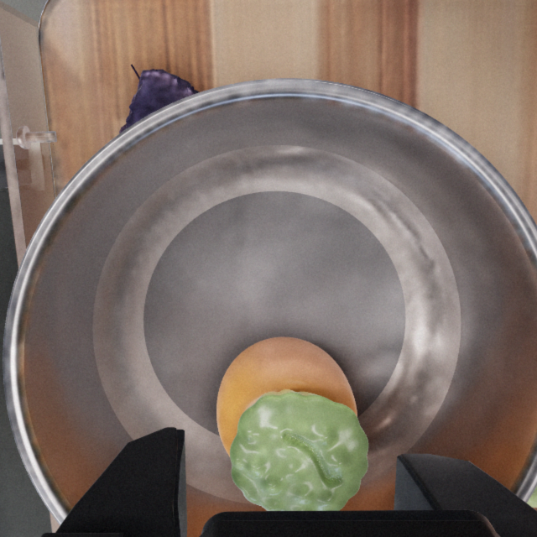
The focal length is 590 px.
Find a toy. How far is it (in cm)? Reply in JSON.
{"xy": [302, 448], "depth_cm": 13.0}
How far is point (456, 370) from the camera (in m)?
0.162
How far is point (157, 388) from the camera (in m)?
0.174
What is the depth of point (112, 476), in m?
0.105
